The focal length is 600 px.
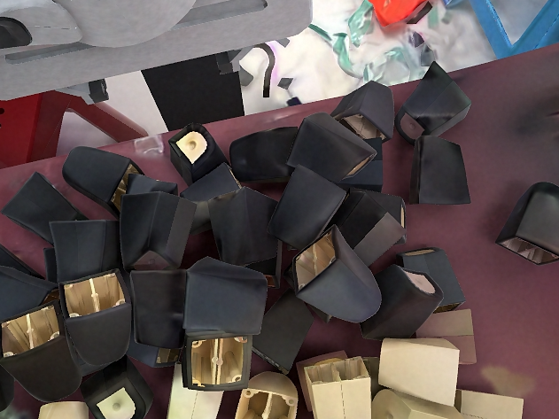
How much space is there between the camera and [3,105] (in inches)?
38.76

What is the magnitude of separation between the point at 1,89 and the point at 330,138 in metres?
0.337

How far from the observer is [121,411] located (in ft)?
1.858

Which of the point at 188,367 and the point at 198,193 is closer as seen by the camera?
the point at 188,367

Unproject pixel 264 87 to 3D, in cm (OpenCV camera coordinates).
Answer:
(-3.7, -29.8, 145.5)

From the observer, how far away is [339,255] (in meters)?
0.526

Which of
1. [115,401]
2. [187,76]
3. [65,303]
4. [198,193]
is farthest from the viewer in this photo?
[187,76]

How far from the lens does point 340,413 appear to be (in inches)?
20.91

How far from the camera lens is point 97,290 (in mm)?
570

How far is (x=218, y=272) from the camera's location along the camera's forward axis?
0.543 meters

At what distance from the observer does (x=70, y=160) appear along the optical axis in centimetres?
67.2

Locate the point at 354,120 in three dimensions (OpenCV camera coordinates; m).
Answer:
(0.085, -0.100, 0.676)

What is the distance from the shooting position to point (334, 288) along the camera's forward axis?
0.539 m

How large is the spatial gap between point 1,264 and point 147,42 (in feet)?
1.297

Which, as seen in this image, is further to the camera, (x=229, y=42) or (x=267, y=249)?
(x=267, y=249)

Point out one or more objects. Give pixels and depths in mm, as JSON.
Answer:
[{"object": "beige tapered block", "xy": [407, 363], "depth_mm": 555}]

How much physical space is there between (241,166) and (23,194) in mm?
238

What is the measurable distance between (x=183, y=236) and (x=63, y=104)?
59.1 cm
